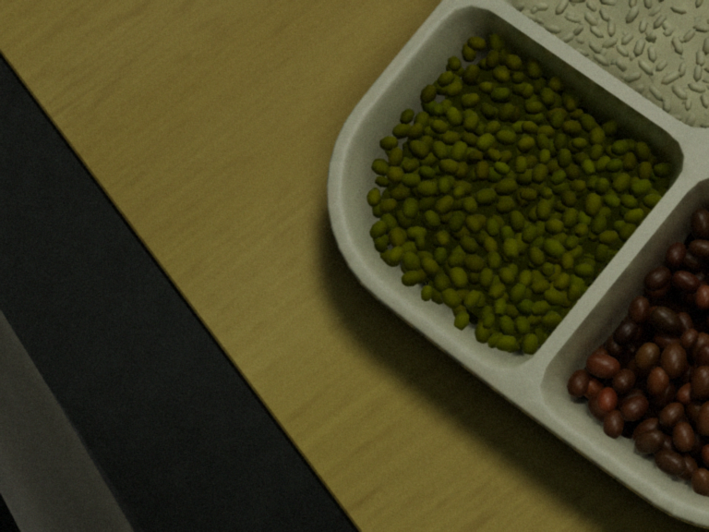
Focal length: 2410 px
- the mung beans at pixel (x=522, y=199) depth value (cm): 61.8
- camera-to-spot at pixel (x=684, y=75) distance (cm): 62.7
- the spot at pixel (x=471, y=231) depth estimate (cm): 61.6
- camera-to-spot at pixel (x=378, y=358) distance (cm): 62.7
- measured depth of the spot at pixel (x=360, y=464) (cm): 61.8
